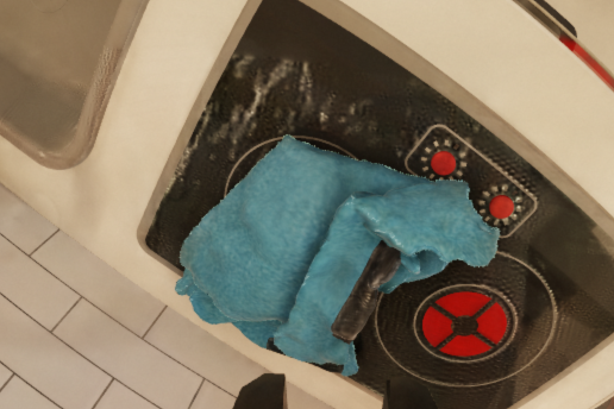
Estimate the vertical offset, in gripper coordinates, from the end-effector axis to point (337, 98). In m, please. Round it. up: 0.06
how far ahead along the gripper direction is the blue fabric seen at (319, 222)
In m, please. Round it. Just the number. 0.10
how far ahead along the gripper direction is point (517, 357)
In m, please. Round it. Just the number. 0.10
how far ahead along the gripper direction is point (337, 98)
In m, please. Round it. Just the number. 0.13
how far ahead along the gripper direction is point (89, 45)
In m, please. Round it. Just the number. 0.23
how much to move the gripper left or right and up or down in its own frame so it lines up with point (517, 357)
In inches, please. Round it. right: 5 / down: 4
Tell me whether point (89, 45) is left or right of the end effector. left
